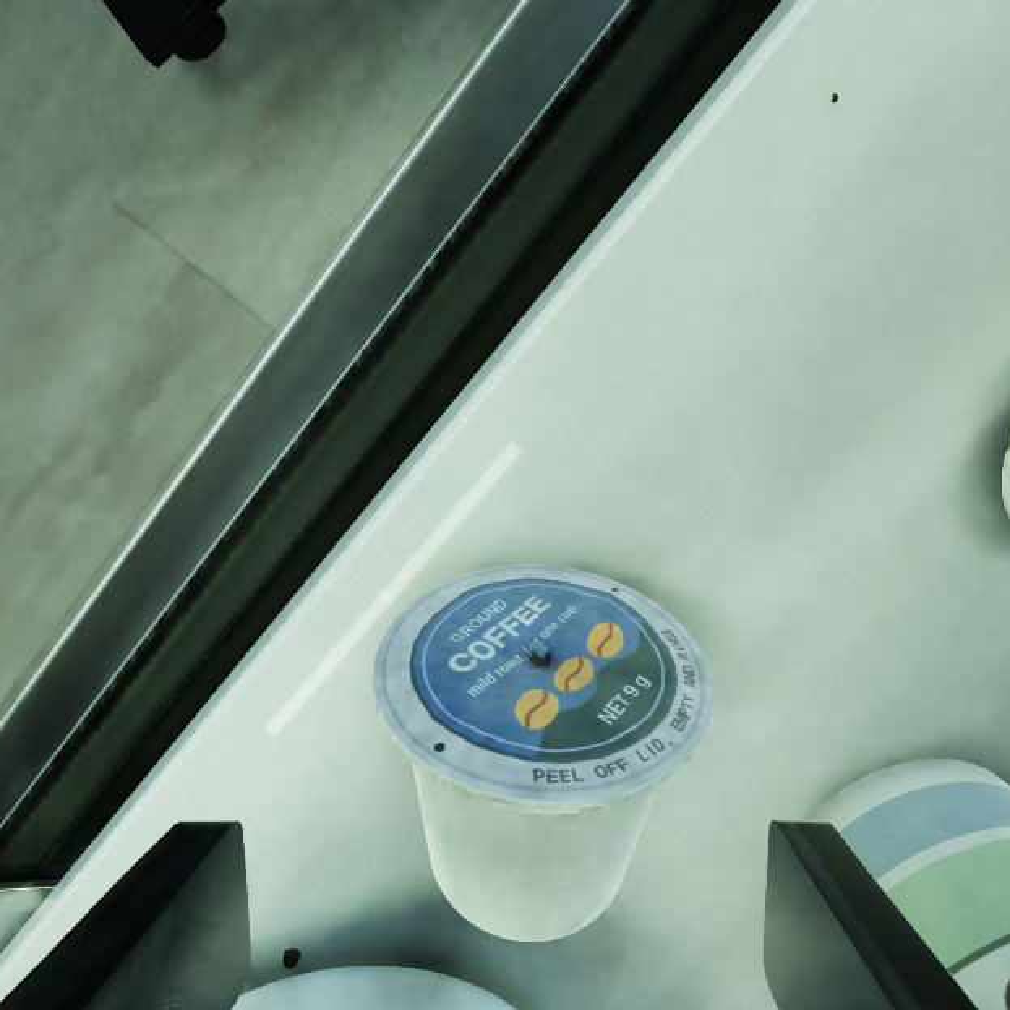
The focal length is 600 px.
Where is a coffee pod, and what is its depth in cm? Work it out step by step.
Location: (577, 660)
Opposite edges: (436, 877), (605, 577)
Apparent size = sqrt((605 - 436)^2 + (877 - 577)^2) = 344 px
True size ≈ 5.6 cm
Depth = focal length * true size / apparent size = 600 * 5.6 / 344 = 9.8 cm
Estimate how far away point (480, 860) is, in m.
0.086
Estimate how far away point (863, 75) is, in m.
0.093
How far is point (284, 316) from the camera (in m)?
0.890
